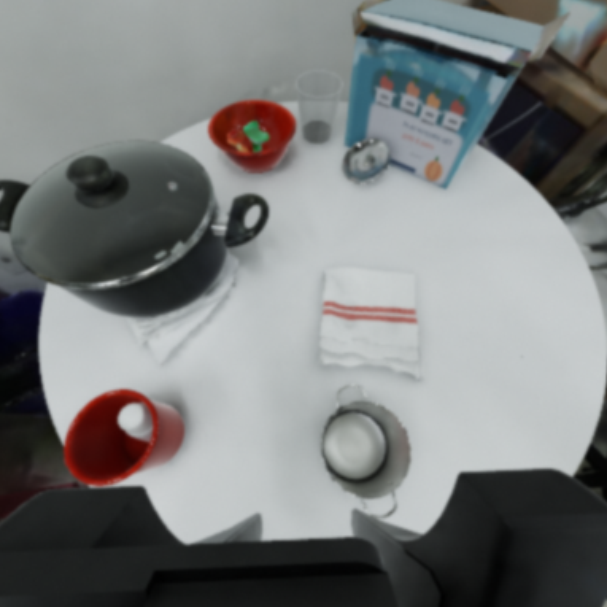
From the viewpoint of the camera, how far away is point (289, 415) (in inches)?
12.43

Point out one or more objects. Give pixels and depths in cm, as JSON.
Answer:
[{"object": "white towel", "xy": [378, 304], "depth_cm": 38.4}, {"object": "silver pot", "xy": [358, 433], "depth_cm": 30.3}, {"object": "red cup", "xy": [115, 456], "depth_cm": 27.0}, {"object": "clear cup", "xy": [321, 123], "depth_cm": 56.6}, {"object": "blue box", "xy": [396, 96], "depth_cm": 48.9}, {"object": "black pot", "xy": [129, 297], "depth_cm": 31.0}]

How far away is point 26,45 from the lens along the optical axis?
608mm

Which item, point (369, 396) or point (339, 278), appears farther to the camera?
point (339, 278)

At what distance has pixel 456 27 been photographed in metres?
0.41

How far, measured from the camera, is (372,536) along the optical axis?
0.268ft

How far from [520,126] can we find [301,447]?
39.84 inches

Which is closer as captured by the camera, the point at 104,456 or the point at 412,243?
the point at 104,456

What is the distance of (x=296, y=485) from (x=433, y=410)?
206 mm

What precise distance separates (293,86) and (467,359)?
2.980 feet

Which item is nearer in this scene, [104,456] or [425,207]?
[104,456]

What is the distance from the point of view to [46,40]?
0.62 metres

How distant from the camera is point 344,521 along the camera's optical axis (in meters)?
0.25

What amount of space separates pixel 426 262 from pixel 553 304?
0.21 meters

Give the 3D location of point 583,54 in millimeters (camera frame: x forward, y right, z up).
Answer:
(690, 653, 550)

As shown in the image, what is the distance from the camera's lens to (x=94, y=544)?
30 millimetres

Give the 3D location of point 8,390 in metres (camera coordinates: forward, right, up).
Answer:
(0.797, -0.978, -0.308)

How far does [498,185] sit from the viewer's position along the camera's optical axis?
1.783 feet
